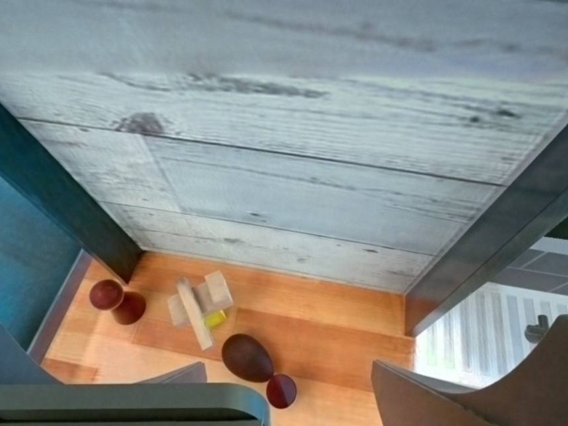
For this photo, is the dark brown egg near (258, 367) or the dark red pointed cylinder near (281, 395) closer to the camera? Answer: The dark red pointed cylinder
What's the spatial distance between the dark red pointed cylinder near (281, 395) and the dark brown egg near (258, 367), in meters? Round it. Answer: About 0.06m
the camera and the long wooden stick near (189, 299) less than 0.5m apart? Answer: Yes
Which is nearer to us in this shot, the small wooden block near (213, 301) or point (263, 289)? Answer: The small wooden block near (213, 301)
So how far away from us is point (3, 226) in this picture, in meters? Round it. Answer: About 0.40m
